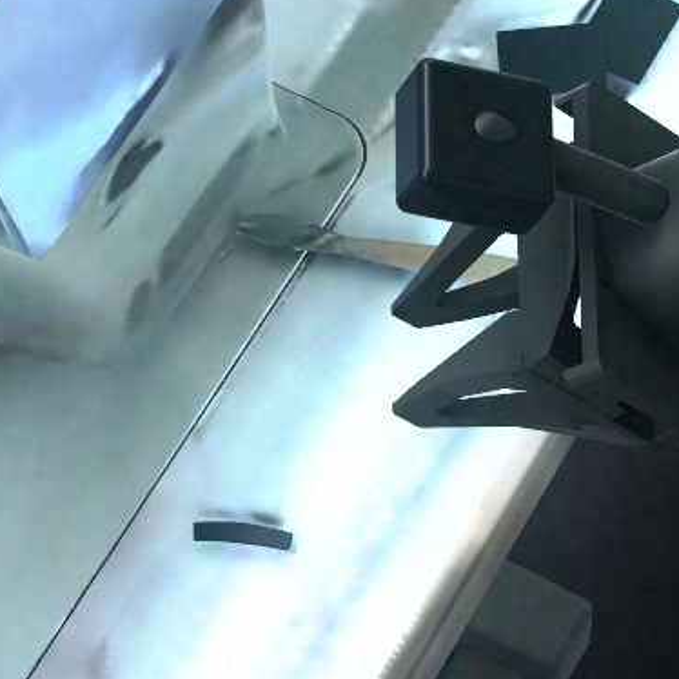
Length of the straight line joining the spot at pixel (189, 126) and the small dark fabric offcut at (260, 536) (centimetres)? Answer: 13.8 centimeters or so.
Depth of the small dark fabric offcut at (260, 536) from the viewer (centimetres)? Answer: About 111.5 centimeters from the camera.
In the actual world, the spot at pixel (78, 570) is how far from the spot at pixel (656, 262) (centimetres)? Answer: The distance is about 24.6 centimeters.
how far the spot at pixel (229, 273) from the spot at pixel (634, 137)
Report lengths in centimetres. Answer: 19.6 centimeters
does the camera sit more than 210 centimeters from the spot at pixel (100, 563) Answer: Nope
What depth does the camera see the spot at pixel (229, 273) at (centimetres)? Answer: Approximately 116.7 centimeters.
